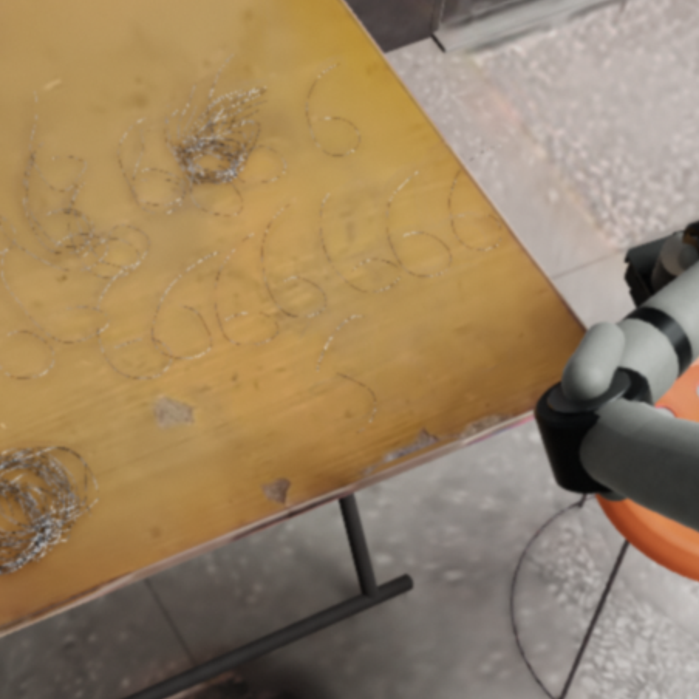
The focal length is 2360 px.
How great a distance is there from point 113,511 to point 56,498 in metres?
0.050

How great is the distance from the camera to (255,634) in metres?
2.582

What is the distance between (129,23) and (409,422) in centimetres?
53.6

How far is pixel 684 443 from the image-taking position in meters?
1.633

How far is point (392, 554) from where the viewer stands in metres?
2.662

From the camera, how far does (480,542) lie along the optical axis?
8.805ft

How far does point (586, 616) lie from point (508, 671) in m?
0.119

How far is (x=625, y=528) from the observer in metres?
2.334

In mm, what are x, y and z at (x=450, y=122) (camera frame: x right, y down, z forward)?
(132, -295, 3069)

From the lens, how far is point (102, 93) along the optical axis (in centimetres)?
226.3

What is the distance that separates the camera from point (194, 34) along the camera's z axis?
91.37 inches

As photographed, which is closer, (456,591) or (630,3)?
(456,591)

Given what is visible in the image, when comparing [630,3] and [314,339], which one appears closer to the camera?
[314,339]

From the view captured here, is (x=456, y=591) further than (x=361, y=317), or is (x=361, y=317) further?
(x=456, y=591)

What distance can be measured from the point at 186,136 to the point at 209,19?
0.567 feet

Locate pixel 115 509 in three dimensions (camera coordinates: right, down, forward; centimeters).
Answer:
(-19.7, 13.5, 198.2)

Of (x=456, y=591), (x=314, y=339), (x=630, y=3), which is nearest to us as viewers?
(x=314, y=339)

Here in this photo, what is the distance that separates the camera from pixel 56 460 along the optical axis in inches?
78.81

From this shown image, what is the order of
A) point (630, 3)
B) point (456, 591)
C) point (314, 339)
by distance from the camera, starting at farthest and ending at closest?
point (630, 3), point (456, 591), point (314, 339)

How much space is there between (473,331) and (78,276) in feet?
1.185

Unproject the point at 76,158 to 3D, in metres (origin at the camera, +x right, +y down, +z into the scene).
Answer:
(-0.256, -0.179, 2.206)

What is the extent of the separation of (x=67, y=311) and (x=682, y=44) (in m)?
1.357

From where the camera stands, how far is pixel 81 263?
2.136 m
